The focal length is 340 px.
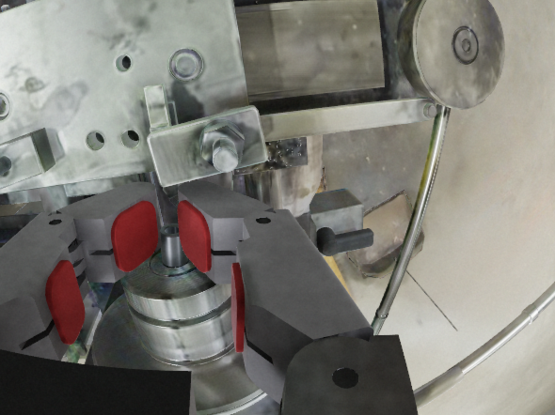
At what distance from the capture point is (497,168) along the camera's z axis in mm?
1370

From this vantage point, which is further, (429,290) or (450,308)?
(450,308)

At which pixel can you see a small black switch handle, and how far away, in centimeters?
[325,239], 50.1 centimeters

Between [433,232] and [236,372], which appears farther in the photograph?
[433,232]

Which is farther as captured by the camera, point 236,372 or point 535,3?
point 535,3

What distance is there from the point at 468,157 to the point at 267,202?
1328mm

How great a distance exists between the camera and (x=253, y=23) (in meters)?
0.197

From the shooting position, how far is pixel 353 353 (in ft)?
0.249

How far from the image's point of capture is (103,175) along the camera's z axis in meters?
0.181

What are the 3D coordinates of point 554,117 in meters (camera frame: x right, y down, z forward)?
(1.450, -0.368, 1.345)

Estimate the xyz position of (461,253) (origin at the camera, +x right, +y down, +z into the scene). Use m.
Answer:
(0.903, 0.250, 1.531)

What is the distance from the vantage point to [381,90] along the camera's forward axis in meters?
0.249

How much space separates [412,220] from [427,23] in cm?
16.7

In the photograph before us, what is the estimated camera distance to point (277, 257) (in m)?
0.112

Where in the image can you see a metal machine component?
(14, 99)

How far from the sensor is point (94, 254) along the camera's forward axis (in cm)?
13.7

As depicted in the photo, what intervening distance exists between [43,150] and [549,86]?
192.6 centimetres

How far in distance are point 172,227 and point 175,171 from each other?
49 mm

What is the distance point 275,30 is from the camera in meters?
0.202
